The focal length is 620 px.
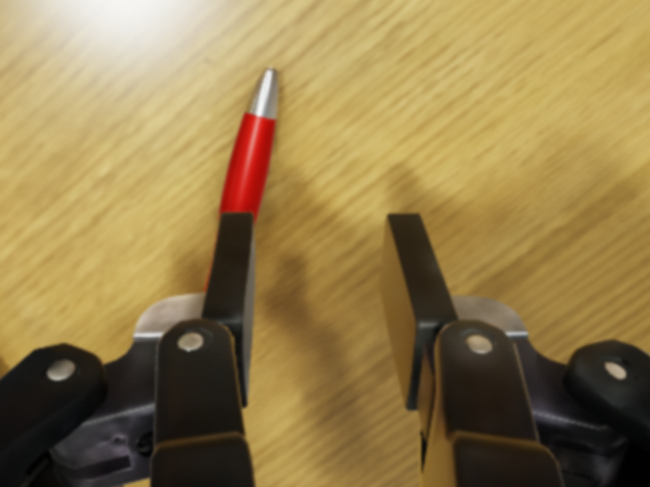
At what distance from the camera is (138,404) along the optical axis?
9.1 cm

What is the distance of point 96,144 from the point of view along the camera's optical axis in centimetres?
19.5

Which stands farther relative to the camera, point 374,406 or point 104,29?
point 374,406

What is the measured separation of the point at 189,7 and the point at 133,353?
0.406 feet

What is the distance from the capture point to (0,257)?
0.204 metres

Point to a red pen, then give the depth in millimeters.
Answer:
(251,141), 188 millimeters

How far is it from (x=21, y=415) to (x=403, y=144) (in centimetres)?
15.3

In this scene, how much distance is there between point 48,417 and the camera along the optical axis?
3.21 inches

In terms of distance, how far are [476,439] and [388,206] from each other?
0.461ft

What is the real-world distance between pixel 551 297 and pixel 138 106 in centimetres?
16.1

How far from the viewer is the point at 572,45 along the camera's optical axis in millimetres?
202

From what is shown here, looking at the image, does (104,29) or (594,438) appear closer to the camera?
(594,438)

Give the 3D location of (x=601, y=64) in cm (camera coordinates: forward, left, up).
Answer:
(20.5, -9.0, 5.9)

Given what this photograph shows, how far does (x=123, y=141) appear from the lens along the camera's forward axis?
0.195 metres

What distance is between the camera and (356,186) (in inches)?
8.27

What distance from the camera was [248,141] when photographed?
0.188 m

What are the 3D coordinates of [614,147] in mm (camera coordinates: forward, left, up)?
(216, -98, 33)

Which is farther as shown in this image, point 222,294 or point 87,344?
point 87,344
